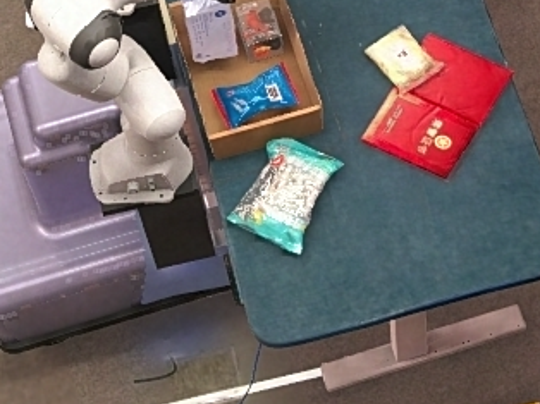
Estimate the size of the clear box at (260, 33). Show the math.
Physical size: about 13.4 cm
Endpoints: (250, 1), (268, 58)
Size in pixels = sqrt((268 - 250)^2 + (58 - 1)^2) = 60 px
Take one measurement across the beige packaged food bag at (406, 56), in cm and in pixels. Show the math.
Physical size: about 10.5 cm
Endpoints: (385, 75), (419, 45)
Size in pixels = sqrt((419 - 385)^2 + (75 - 45)^2) = 45 px
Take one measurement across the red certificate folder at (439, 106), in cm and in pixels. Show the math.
Physical size: about 18.2 cm
Endpoints: (411, 89), (477, 131)
Size in pixels = sqrt((477 - 411)^2 + (131 - 89)^2) = 78 px
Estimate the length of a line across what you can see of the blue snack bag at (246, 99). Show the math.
Physical size: about 16.8 cm
Endpoints: (220, 110), (290, 82)
Size in pixels = sqrt((290 - 220)^2 + (110 - 82)^2) = 75 px
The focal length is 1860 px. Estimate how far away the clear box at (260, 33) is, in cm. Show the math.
Distance = focal length * physical size / size in pixels = 1860 * 13.4 / 60 = 415.4 cm
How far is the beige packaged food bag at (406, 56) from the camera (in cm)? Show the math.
Distance = focal length * physical size / size in pixels = 1860 * 10.5 / 45 = 434.0 cm
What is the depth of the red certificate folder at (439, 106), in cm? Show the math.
Distance = focal length * physical size / size in pixels = 1860 * 18.2 / 78 = 434.0 cm
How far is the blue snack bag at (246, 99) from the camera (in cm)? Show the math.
Distance = focal length * physical size / size in pixels = 1860 * 16.8 / 75 = 416.6 cm
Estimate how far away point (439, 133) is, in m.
4.13
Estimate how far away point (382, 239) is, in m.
4.01
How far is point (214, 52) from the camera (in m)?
4.14
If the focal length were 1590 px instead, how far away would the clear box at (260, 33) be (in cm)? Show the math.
Distance = focal length * physical size / size in pixels = 1590 * 13.4 / 60 = 355.1 cm
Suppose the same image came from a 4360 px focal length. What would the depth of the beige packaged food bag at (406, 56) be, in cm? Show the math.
Distance = focal length * physical size / size in pixels = 4360 * 10.5 / 45 = 1017.3 cm
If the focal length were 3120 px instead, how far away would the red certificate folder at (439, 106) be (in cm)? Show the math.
Distance = focal length * physical size / size in pixels = 3120 * 18.2 / 78 = 728.0 cm
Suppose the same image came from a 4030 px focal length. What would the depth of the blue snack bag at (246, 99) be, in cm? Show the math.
Distance = focal length * physical size / size in pixels = 4030 * 16.8 / 75 = 902.7 cm
